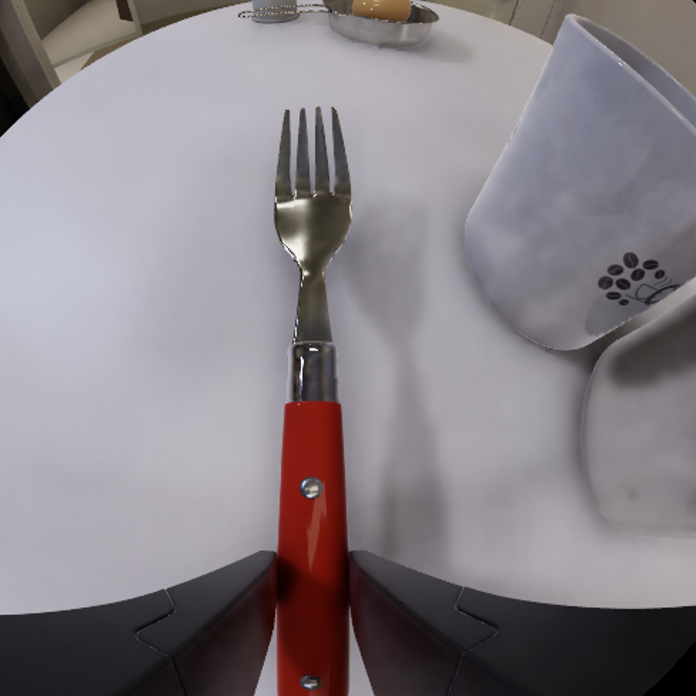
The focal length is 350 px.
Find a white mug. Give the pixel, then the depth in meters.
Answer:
(571, 186), 0.069 meters

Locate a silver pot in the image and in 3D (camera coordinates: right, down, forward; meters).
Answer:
(671, 385), at (0.097, 0.013, 0.071)

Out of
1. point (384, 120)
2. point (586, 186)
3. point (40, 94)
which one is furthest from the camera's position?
point (40, 94)

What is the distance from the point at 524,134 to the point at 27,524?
21.9 cm

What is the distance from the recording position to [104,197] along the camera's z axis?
0.415ft

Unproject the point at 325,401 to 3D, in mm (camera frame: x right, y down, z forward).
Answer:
(-5, 12, 77)

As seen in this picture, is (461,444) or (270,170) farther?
(270,170)

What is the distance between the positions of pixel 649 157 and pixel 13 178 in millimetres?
302

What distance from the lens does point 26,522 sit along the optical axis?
7.9 cm

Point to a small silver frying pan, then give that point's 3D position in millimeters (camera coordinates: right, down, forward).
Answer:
(362, 30), at (20, -237, 182)

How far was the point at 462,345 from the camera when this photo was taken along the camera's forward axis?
0.396 feet

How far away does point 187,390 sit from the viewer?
10.5cm

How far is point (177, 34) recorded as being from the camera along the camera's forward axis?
0.195 metres

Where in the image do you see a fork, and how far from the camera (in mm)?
[313, 401], 77 mm

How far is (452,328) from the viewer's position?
4.82 inches

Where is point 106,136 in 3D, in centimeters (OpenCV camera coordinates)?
(-14.2, -12.6, 14.1)

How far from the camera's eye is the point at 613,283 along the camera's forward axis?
77 mm

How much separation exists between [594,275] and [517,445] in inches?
2.48

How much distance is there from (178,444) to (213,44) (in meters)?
0.293

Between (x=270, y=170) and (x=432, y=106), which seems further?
(x=432, y=106)

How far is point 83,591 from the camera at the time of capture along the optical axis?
7.6 centimetres
